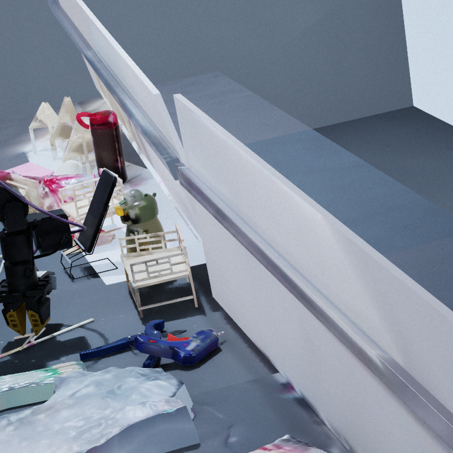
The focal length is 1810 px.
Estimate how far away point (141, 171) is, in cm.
422.0
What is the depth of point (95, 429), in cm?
278.8
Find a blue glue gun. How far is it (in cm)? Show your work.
Pixel: (177, 347)
Edges: (139, 351), (218, 345)
Size in the image = √((218 - 139)² + (351 - 345)²) = 79 px
Physical size ≈ 14.1 cm
Distance from the camera = focal length · physical size / size in the image = 1810 · 14.1 / 79 = 323.1 cm
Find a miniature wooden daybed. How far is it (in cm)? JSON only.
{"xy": [167, 266], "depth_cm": 337.9}
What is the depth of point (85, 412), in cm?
285.2
